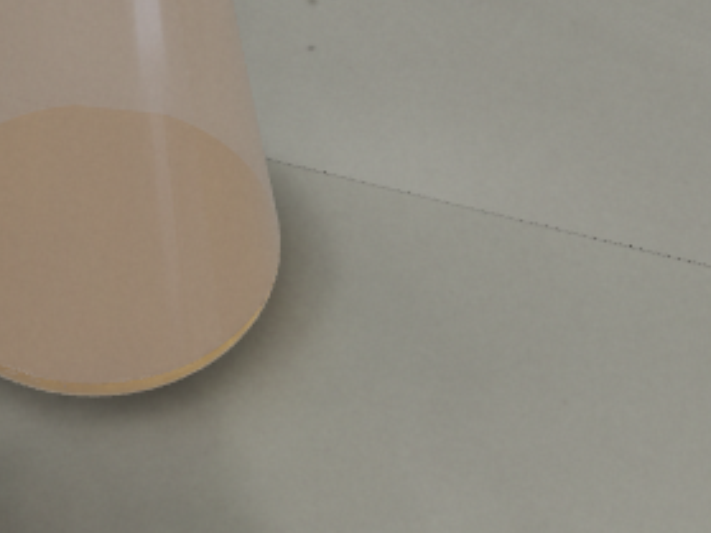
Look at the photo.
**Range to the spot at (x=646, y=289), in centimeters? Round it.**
31 cm.

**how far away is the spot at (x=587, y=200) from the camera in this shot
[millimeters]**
327 mm.

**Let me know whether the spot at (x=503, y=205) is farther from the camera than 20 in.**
No.

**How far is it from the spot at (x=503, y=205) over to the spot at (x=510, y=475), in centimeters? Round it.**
10 cm.

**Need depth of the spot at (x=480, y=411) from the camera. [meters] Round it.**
0.26 m.

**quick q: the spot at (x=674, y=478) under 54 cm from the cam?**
Yes.

